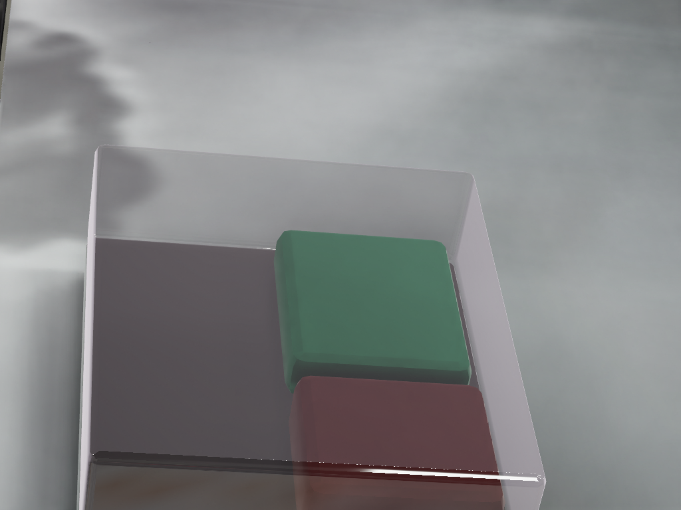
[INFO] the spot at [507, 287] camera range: 53.7 cm.
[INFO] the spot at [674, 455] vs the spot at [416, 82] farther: The spot at [416, 82].
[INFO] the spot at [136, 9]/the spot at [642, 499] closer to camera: The spot at [642, 499].
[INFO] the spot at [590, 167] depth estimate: 59.2 cm.
